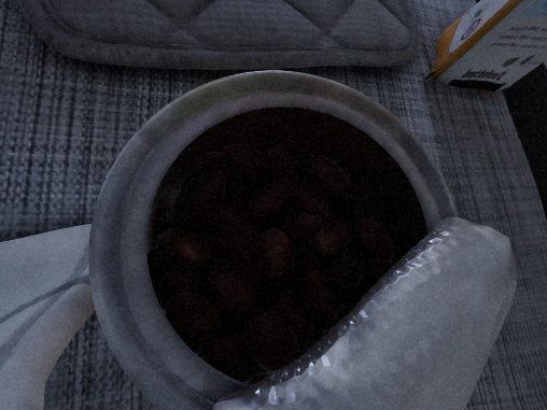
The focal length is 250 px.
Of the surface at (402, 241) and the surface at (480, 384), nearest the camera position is the surface at (402, 241).
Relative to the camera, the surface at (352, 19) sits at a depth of 149 mm.
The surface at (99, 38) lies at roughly 125 mm from the camera.
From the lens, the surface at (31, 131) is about 120 mm away.
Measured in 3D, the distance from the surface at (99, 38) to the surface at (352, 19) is 130 mm.
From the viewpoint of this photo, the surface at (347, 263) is 77 mm away.
